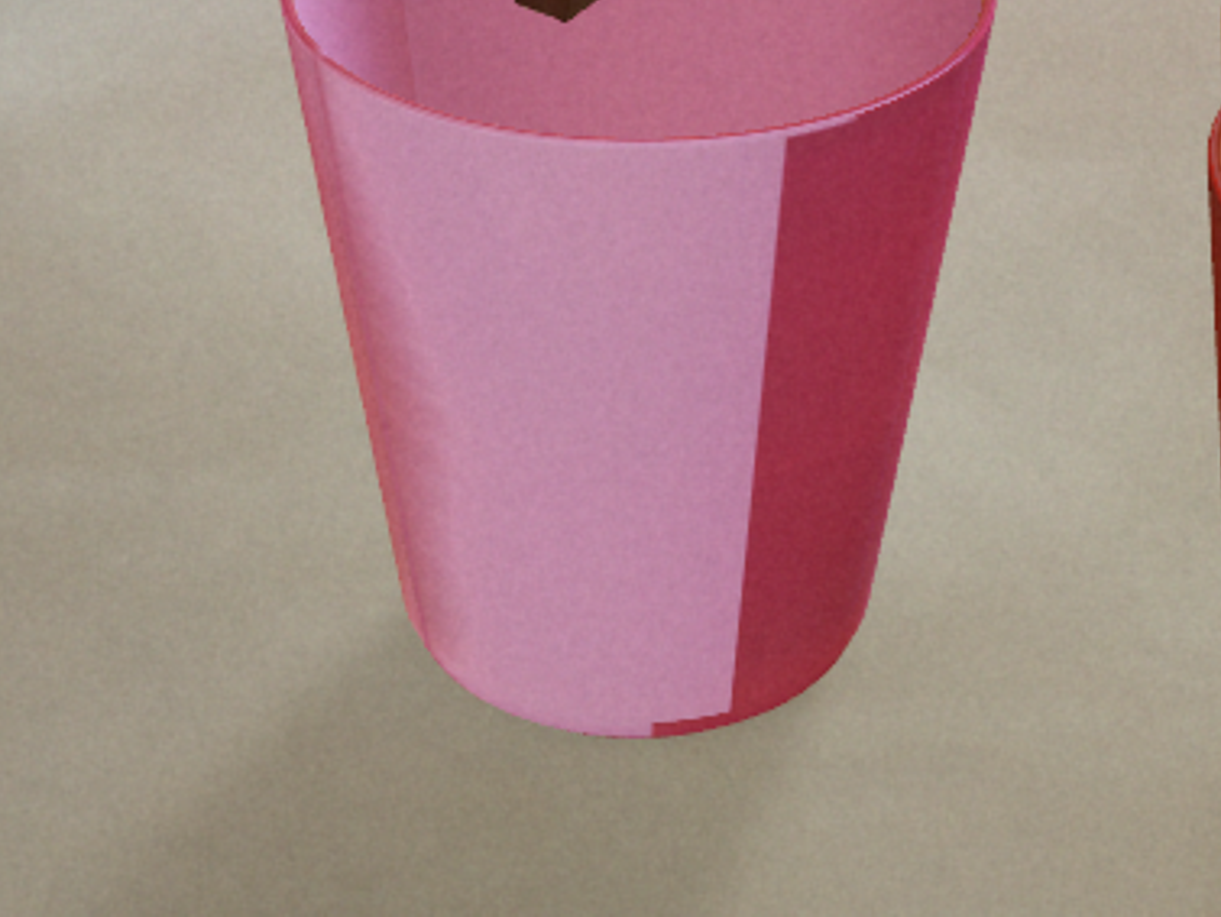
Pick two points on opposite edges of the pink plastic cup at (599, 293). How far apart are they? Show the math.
Actual size ~ 6.3 cm
Opposite edges: (340, 297), (935, 290)
Apparent size = sqrt((935 - 340)**2 + (297 - 290)**2) = 595 px
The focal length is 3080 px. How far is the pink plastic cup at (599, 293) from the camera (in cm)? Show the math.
Distance = focal length * actual size / apparent size = 3080 * 6.3 / 595 = 32.6 cm
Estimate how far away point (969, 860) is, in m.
0.33
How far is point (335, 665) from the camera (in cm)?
35.8
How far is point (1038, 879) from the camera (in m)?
0.33
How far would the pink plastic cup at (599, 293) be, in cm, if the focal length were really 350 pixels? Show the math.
Distance = focal length * actual size / apparent size = 350 * 6.3 / 595 = 3.7 cm
